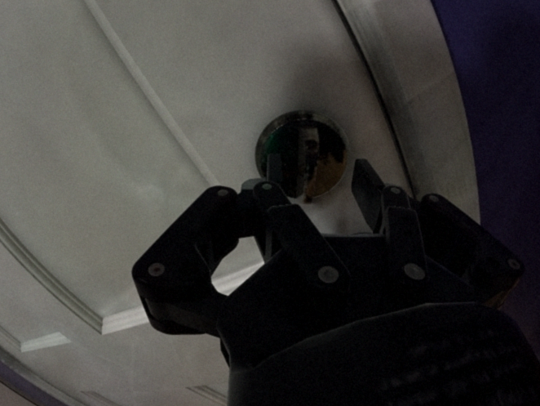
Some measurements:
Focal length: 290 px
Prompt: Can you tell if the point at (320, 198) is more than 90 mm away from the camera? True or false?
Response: True

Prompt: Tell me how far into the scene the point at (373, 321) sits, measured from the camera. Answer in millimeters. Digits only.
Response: 42

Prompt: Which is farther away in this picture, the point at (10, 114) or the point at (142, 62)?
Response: point at (10, 114)

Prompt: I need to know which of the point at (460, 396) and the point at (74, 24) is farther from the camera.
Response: point at (74, 24)

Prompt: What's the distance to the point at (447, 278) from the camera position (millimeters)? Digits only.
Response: 80

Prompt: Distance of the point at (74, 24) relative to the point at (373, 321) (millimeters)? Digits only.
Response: 239

